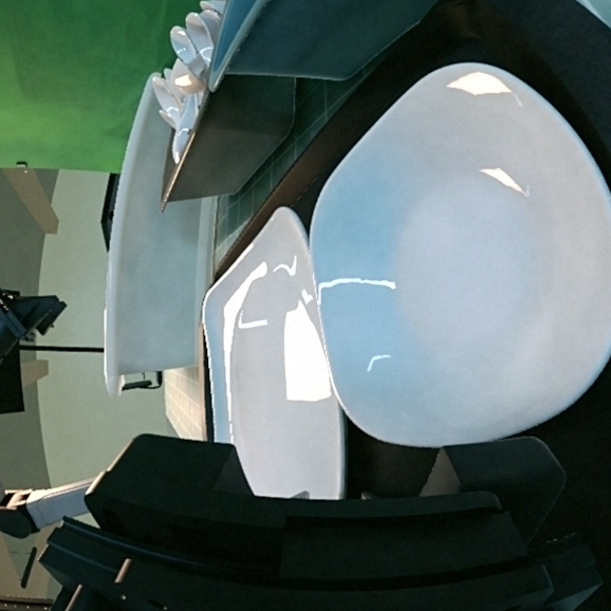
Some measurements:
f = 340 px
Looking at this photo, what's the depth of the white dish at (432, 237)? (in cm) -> 13.1 cm.
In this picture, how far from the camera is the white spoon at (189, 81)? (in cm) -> 20.6 cm.
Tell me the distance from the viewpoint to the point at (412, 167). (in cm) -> 13.1 cm.
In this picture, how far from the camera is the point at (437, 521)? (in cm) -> 3.3 cm.
